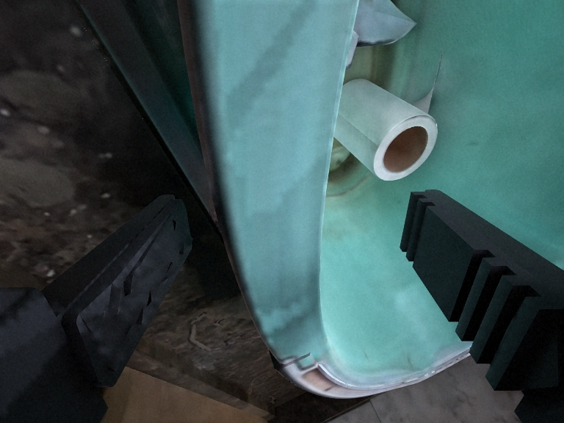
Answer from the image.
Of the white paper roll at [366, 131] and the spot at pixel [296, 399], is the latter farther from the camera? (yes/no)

Yes.

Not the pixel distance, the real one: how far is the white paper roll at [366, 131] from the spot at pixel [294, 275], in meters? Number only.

0.223

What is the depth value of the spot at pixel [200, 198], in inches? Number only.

7.6

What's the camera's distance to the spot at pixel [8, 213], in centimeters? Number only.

15.2

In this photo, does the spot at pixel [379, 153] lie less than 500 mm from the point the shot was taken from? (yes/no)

Yes.

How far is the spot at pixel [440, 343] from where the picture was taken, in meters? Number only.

0.277

